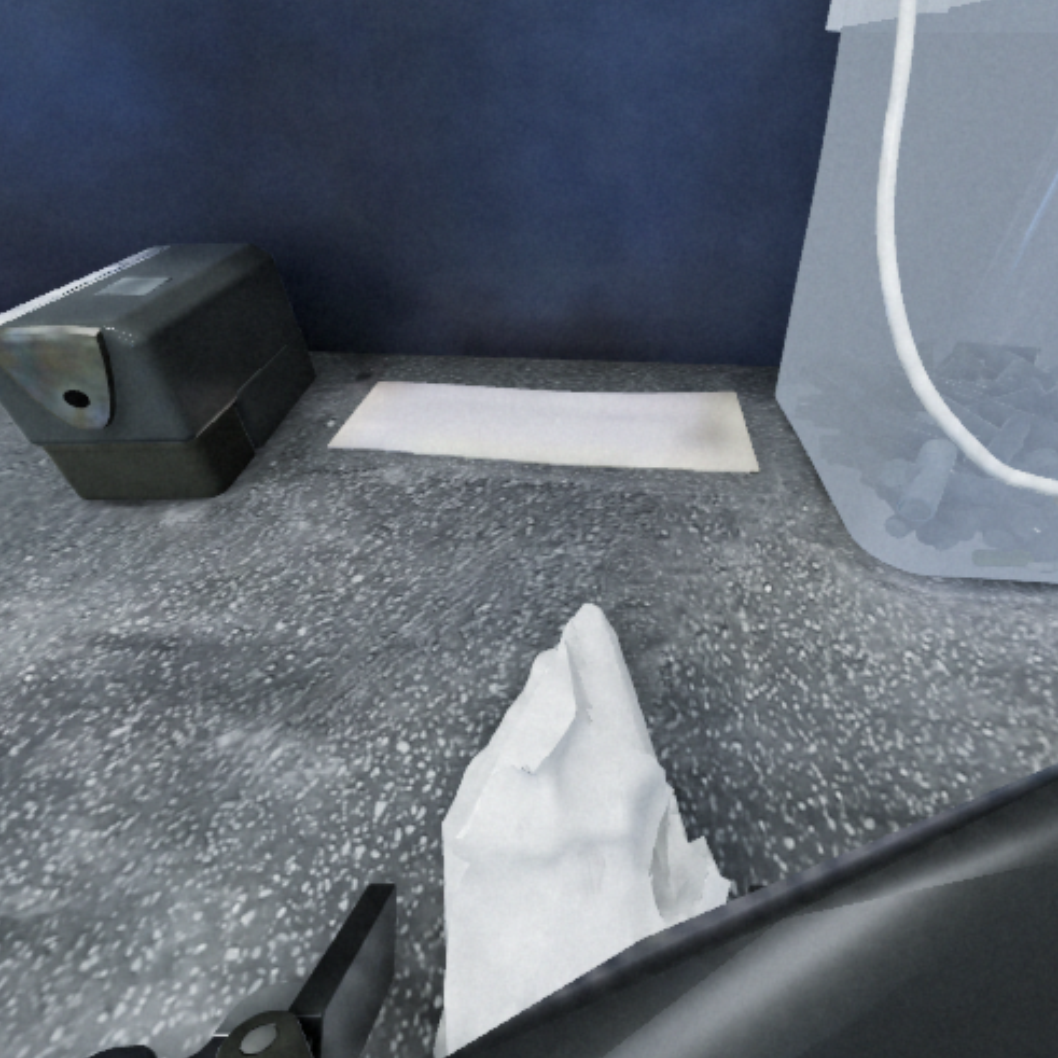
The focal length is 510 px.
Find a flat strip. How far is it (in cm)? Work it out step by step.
Position in the image: (574, 438)
Edges: (349, 418), (747, 433)
Span in the image = sqrt((747 - 349)^2 + (433 - 418)^2) = 398 px
Real span: about 26.9 cm
Distance = focal length * real span / span in the image = 510 * 26.9 / 398 = 34.5 cm
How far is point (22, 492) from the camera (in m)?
0.291
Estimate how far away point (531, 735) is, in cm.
11.4
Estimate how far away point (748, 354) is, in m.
0.407
